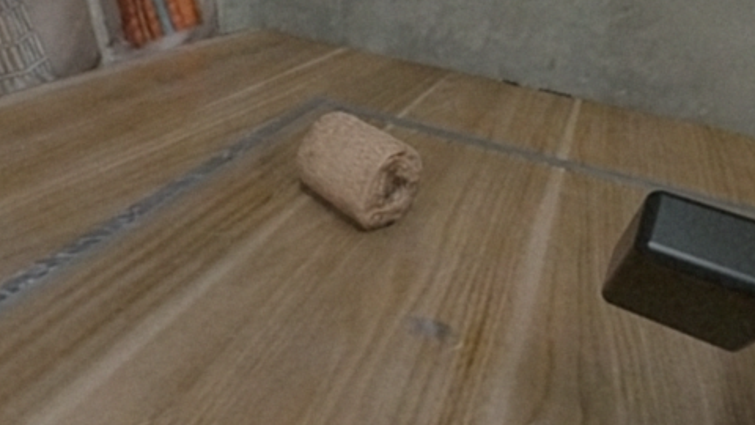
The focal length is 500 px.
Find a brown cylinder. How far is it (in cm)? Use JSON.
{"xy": [338, 162], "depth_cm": 33.9}
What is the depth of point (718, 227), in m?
0.133
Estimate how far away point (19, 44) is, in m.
0.520
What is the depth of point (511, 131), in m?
0.543
